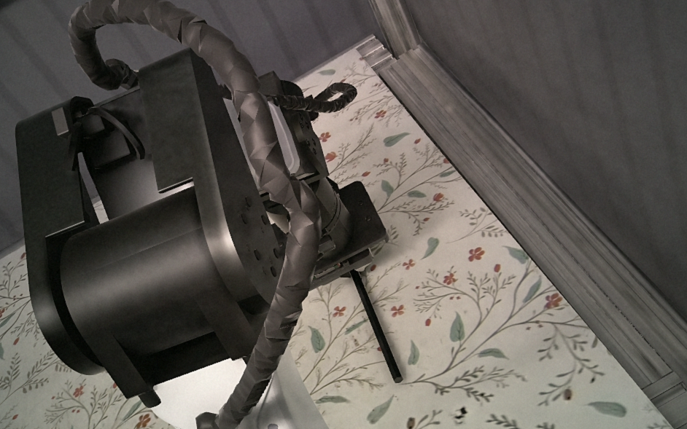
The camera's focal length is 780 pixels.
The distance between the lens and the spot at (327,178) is 0.682 m.
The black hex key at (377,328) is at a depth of 0.733 m.
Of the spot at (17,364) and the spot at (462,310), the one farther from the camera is the spot at (17,364).
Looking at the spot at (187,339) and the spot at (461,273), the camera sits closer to the spot at (187,339).
